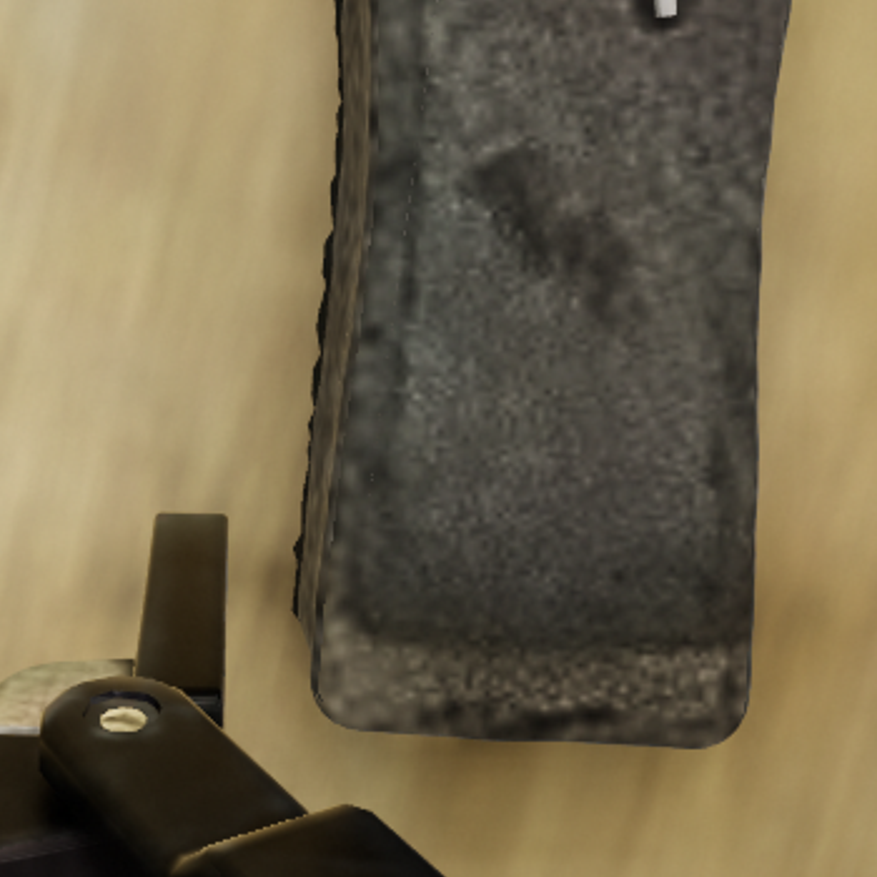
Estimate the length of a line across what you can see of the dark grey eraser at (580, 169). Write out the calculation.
Real size ~ 5.0 cm
Edges: (335, 148), (766, 185)
Size in the image = sqrt((766 - 335)**2 + (185 - 148)**2) = 433 px
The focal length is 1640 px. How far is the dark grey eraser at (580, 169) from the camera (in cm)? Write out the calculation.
Depth = focal length * real size / size in the image = 1640 * 5.0 / 433 = 18.9 cm
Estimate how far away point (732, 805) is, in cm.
21.5
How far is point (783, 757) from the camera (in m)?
0.214
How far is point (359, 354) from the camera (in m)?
0.179
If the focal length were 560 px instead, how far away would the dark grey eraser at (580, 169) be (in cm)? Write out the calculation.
Depth = focal length * real size / size in the image = 560 * 5.0 / 433 = 6.5 cm
